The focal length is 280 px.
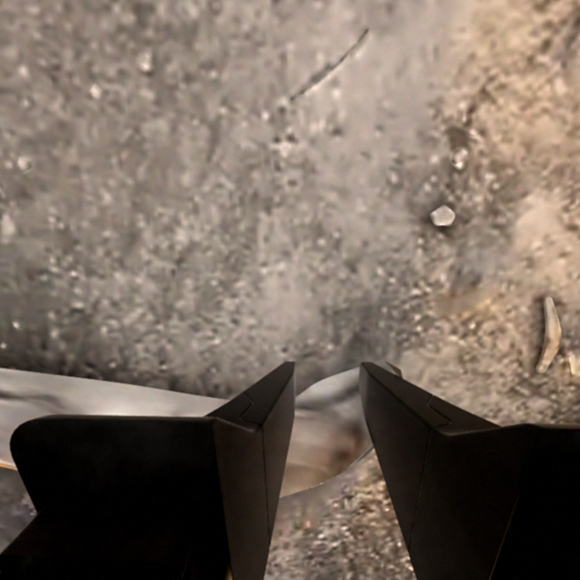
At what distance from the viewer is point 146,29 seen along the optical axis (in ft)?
0.569

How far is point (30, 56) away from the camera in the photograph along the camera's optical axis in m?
0.171

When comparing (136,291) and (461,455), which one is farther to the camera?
(136,291)

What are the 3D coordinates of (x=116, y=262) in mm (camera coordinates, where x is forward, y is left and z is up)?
(170, 102, 12)

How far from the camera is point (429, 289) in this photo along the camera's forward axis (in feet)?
0.579

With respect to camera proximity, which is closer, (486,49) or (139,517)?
(139,517)

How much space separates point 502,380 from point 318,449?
0.133 m

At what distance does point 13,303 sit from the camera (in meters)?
0.168

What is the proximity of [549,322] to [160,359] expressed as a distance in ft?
0.808

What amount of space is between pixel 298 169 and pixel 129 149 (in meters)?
0.095

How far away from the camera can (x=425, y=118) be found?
17.8 cm

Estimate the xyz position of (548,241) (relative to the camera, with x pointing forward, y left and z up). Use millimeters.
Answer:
(179, -161, 25)

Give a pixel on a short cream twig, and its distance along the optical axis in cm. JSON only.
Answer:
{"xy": [549, 307], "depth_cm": 17.5}

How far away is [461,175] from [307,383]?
156mm

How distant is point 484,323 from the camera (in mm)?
177

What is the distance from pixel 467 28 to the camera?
0.588ft

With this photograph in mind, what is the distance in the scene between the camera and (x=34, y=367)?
0.549ft
